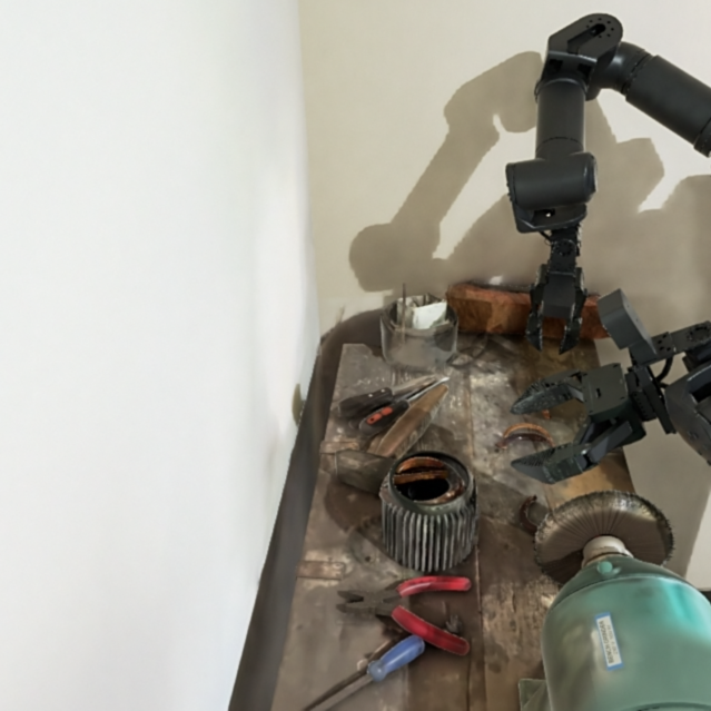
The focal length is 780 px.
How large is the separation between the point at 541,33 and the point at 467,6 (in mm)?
142

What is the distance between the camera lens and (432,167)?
154.8cm

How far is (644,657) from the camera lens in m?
0.71

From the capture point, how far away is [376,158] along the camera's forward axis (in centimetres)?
154.9

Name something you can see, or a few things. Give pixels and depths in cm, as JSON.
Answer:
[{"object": "red handled pliers", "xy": [376, 605], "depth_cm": 103.4}, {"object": "grey finned motor stator", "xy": [418, 529], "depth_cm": 106.0}, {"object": "black handled knife", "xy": [366, 402], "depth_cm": 140.5}, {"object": "hammer", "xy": [355, 470], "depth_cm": 123.6}]

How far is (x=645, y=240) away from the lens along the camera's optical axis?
1.59 m

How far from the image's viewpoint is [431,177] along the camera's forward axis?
1.56 meters

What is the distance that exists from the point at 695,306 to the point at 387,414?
0.76 meters

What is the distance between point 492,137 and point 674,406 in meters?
0.88

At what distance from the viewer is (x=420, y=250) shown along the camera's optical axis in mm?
1651

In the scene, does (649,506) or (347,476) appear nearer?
(649,506)

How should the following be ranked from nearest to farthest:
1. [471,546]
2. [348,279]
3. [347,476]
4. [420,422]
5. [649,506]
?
[649,506]
[471,546]
[347,476]
[420,422]
[348,279]

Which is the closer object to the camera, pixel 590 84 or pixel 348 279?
pixel 590 84

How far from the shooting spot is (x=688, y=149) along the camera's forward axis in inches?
58.28

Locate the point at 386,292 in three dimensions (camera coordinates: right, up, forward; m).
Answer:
(0.069, 0.140, 1.713)

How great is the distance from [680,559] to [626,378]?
144.4 cm

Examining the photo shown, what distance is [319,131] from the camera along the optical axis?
153.0 centimetres

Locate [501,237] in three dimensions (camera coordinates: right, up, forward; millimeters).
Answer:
(304, 246, 1616)
